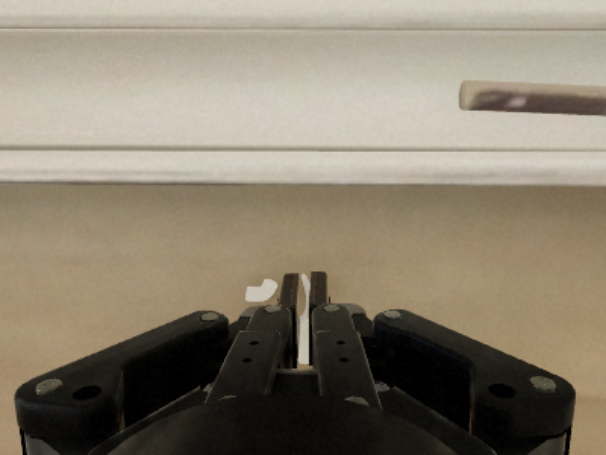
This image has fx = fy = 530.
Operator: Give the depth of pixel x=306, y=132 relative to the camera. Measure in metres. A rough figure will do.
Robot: It's roughly 0.18 m from the lens.
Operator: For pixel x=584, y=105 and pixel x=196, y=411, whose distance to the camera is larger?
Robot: It's pixel x=584, y=105.
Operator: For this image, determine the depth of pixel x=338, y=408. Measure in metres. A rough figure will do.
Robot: I'd estimate 0.07 m.
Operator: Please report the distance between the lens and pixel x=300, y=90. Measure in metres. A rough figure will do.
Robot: Somewhere near 0.17 m.
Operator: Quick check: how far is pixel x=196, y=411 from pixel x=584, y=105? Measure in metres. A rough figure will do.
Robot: Best guess: 0.15 m.
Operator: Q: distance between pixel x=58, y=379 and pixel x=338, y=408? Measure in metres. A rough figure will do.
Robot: I'd say 0.08 m.
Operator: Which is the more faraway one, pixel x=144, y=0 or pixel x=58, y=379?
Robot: Pixel x=144, y=0.
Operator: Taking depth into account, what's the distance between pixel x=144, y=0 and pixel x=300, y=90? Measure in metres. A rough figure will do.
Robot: Roughly 0.05 m in a straight line.
